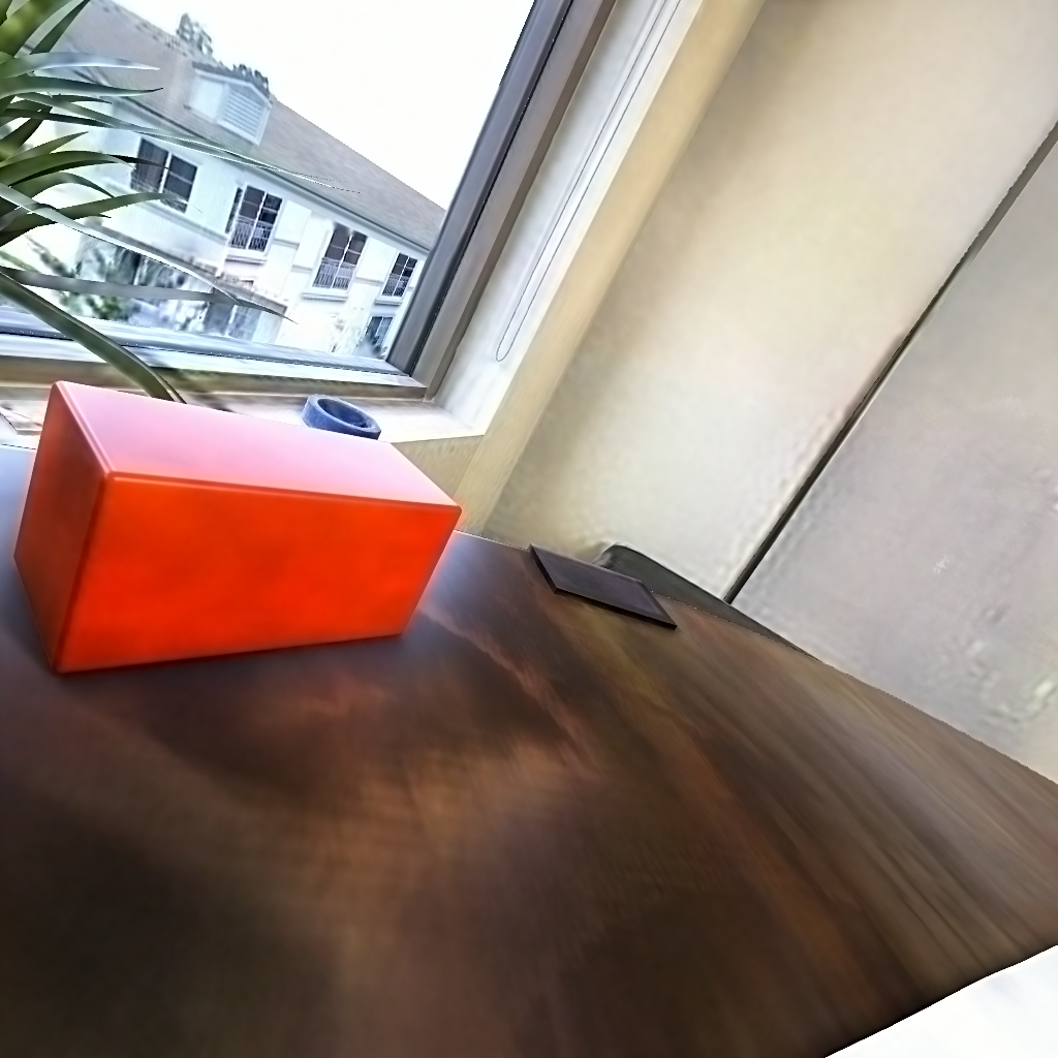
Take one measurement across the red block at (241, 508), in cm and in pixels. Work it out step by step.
Physical span ≈ 4.1 cm
Edge pixels: (214, 656), (259, 417)
Apparent span = sqrt((259 - 214)^2 + (656 - 417)^2) = 243 px
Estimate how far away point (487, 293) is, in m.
1.169
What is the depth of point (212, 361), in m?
0.751
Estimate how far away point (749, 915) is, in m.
0.106
